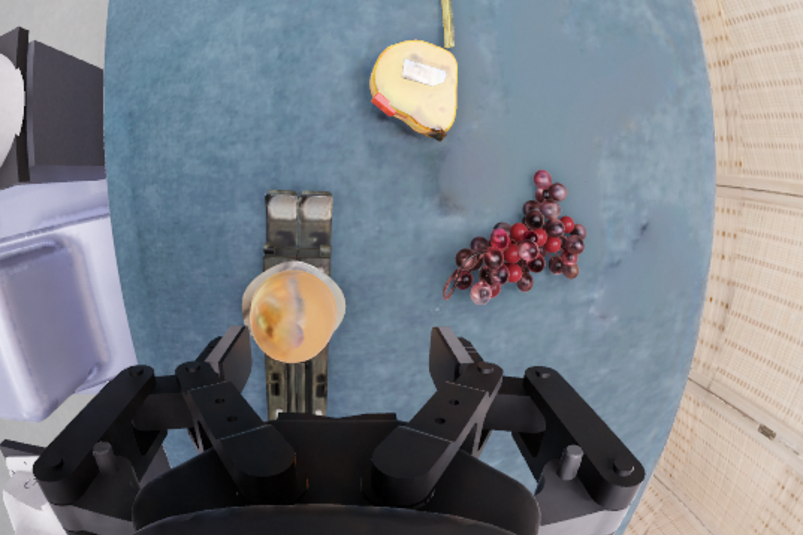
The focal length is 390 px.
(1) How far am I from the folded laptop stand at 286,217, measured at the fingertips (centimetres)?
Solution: 17.4 centimetres.
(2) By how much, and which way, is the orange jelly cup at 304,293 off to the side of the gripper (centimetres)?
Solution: Left by 2.7 centimetres.
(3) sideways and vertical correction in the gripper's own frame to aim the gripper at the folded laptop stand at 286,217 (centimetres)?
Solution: Left by 4.6 centimetres; up by 3.9 centimetres.
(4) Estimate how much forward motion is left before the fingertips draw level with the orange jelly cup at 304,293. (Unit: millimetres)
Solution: 112 millimetres.
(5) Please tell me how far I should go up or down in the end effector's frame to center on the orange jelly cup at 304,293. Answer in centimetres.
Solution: Down by 1.1 centimetres.
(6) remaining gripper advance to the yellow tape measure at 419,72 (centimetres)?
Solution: 14.5 centimetres.
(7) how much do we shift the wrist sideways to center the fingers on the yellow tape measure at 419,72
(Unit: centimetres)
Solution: Right by 6.0 centimetres.
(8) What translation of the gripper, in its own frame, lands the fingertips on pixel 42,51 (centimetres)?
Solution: Left by 32.6 centimetres; up by 23.0 centimetres; forward by 17.3 centimetres.
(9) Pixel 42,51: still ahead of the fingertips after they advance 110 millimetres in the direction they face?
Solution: Yes.
